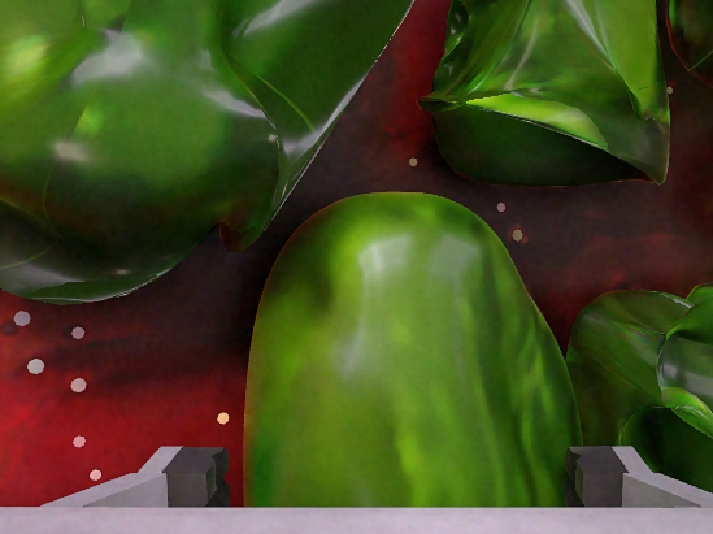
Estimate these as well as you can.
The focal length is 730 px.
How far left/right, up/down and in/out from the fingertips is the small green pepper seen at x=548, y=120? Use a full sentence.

Measured from the fingertips in the gripper frame, the small green pepper seen at x=548, y=120 lies 36 mm right, 82 mm up and 16 mm forward.

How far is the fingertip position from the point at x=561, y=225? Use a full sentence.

The gap from the gripper tips to the point at x=561, y=225 is around 101 mm.

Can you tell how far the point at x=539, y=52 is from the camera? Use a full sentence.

The depth of the point at x=539, y=52 is 173 mm.

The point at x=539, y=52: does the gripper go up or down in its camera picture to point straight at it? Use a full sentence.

In image space, the end effector points at the point at x=539, y=52 after moving up.

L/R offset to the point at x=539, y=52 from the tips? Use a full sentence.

The horizontal offset in the image from the tool tip to the point at x=539, y=52 is 34 mm right.

